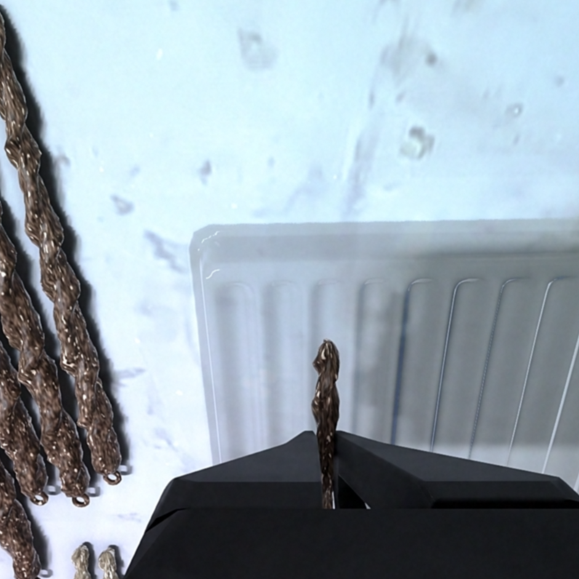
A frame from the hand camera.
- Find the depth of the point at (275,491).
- 0.050 m
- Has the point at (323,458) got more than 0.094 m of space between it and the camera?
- Yes
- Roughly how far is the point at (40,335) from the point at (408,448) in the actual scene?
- 0.124 m
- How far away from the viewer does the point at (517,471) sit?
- 0.058 m
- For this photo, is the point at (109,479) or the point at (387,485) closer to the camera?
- The point at (387,485)
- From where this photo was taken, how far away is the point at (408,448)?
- 0.082 m
